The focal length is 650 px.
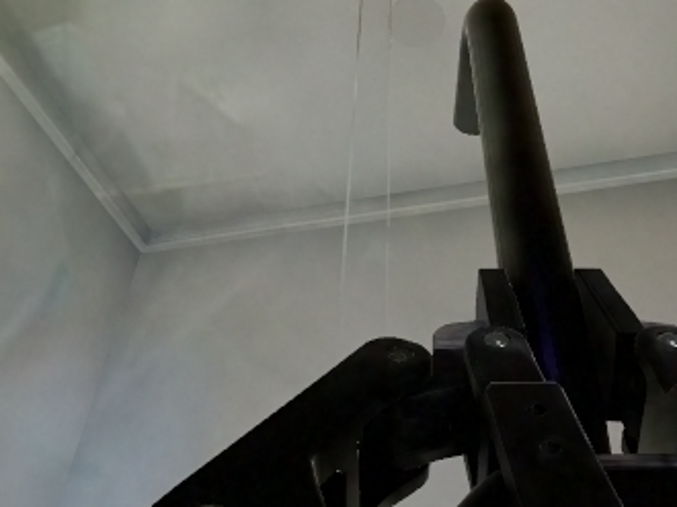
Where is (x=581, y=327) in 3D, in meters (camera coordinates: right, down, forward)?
(0.056, 0.017, 0.144)

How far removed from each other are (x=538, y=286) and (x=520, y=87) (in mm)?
78

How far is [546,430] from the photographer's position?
0.286 ft

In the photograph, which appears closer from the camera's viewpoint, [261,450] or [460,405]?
[261,450]

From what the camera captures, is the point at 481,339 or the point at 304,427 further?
the point at 481,339

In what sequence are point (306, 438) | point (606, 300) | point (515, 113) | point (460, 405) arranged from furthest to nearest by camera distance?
point (515, 113) → point (606, 300) → point (460, 405) → point (306, 438)

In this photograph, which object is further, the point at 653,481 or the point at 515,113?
the point at 515,113

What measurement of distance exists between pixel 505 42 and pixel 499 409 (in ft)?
0.517

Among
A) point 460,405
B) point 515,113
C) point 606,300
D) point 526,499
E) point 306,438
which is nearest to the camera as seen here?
point 526,499

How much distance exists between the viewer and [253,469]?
90mm

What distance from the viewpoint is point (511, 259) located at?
159 millimetres

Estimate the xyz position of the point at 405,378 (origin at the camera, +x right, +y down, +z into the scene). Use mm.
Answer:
(12, 22, 112)

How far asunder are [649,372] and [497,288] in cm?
4.4

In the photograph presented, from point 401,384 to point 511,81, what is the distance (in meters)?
0.126

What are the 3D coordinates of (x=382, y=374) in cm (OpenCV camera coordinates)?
(0.8, 2.1, 11.2)

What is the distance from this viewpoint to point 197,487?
88mm

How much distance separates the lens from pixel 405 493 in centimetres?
12.0

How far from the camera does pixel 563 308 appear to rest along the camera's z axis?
5.72 inches

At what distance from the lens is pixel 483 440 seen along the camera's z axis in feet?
0.336

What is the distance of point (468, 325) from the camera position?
0.458ft

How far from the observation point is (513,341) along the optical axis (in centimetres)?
12.0

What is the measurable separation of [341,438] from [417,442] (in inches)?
1.05

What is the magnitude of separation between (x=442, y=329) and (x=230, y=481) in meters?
0.063
